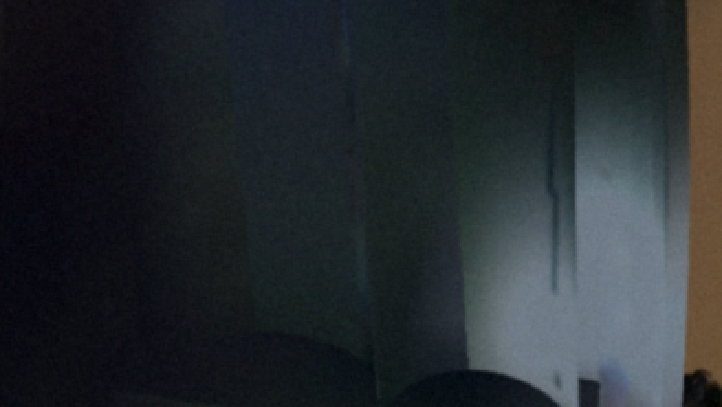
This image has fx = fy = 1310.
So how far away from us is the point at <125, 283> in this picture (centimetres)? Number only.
9.6
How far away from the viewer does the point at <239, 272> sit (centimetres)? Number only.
9.4
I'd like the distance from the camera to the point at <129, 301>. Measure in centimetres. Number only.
9.7
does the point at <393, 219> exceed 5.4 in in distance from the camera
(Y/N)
N
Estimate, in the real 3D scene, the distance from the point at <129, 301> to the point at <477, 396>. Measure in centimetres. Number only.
2.7
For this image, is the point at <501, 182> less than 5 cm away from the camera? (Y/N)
N
